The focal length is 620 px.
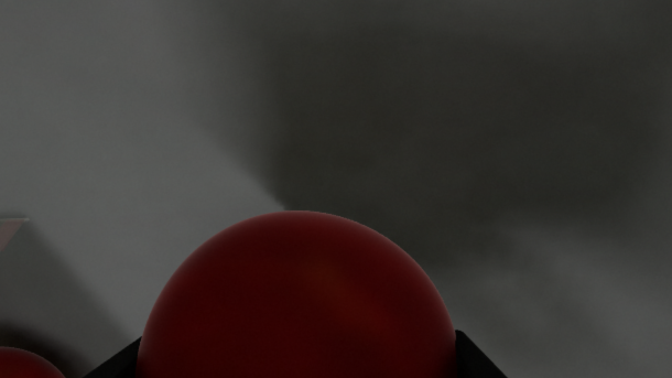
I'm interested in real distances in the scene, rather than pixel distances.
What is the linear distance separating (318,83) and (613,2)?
70 mm

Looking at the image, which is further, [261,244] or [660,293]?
[660,293]

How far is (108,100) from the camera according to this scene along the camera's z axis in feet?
0.598

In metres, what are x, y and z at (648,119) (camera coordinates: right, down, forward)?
(0.070, -0.016, 0.138)

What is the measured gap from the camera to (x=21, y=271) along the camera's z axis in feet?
0.889

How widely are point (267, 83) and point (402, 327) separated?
0.243 ft

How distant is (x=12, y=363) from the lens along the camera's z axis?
0.987 ft

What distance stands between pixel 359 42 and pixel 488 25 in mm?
30

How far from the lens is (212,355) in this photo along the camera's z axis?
0.113m

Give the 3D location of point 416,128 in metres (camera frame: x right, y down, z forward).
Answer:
(0.021, -0.015, 0.158)

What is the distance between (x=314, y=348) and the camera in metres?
0.112

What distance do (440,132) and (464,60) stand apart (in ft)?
0.074

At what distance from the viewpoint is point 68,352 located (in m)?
0.318

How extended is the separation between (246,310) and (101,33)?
0.092m

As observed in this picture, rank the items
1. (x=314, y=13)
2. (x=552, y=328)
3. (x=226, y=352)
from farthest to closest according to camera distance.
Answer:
(x=552, y=328) > (x=314, y=13) > (x=226, y=352)

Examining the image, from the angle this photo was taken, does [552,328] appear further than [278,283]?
Yes

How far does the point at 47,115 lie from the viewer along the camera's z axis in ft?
0.637

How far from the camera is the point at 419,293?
0.426 ft

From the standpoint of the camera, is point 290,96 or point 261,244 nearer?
point 261,244

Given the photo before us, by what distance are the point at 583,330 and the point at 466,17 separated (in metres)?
0.115

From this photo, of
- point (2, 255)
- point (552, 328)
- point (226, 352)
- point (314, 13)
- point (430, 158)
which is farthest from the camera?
point (2, 255)

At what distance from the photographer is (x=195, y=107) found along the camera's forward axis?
17.4 cm

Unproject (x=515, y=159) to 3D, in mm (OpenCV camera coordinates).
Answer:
(45, -8, 157)
